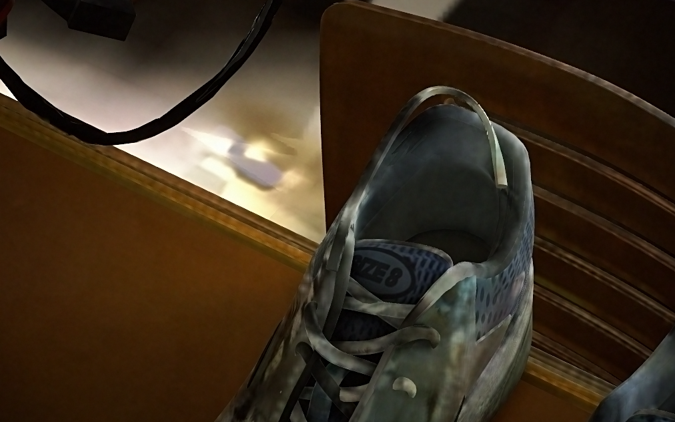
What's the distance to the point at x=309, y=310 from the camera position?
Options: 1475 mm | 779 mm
779 mm

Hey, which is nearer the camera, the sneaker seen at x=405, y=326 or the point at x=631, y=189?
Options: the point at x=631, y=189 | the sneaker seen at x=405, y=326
the sneaker seen at x=405, y=326

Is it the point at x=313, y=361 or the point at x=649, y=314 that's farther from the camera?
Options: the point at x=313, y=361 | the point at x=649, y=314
the point at x=649, y=314

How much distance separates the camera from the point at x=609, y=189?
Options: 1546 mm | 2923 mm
1546 mm

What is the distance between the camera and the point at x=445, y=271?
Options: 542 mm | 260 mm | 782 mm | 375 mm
782 mm

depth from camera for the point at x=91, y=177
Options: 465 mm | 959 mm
959 mm

